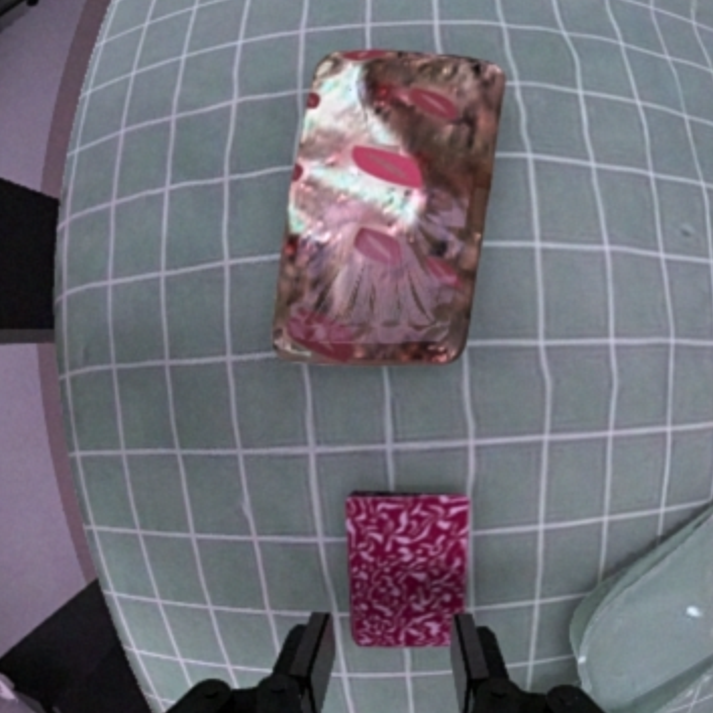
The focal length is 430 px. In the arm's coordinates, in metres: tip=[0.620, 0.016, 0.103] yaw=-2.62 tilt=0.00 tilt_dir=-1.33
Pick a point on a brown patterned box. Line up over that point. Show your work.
Brown patterned box: pixel (386, 259)
Where the gripper would land: (395, 565)
Error right in the picture ≈ -0.002 m
Error up in the picture ≈ 0.137 m
Picture right, in the arm's axes = (cos(yaw), sin(yaw)) = (cos(-2.62), sin(-2.62)) = (-0.867, -0.498)
Picture up, in the arm's axes = (-sin(yaw), cos(yaw)) = (0.498, -0.867)
Move = error right × picture right + error up × picture up = -0.002 × (-0.867, -0.498) + 0.137 × (0.498, -0.867) = (0.070, -0.118) m
Goal = tip + move = (0.620, 0.016) + (0.070, -0.118) = (0.690, -0.102) m
Length of the move = √(0.070² + (-0.118)²) = 0.137 m
Lined up to begin with (within 0.02 m)? 0.137 ≥ 0.02, so no
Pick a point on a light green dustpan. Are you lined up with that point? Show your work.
Light green dustpan: pixel (641, 623)
Where the gripper would land: (395, 565)
Error right in the picture ≈ 0.154 m
Error up in the picture ≈ -0.065 m
Picture right, in the arm's axes = (cos(yaw), sin(yaw)) = (cos(-2.62), sin(-2.62)) = (-0.867, -0.498)
Picture up, in the arm's axes = (-sin(yaw), cos(yaw)) = (0.498, -0.867)
Move = error right × picture right + error up × picture up = 0.154 × (-0.867, -0.498) + (-0.065) × (0.498, -0.867) = (-0.166, -0.020) m
Goal = tip + move = (0.620, 0.016) + (-0.166, -0.020) = (0.454, -0.004) m
Length of the move = √((-0.166)² + (-0.020)²) = 0.167 m
Lined up (within 0.02 m)? 0.167 ≥ 0.02, so no
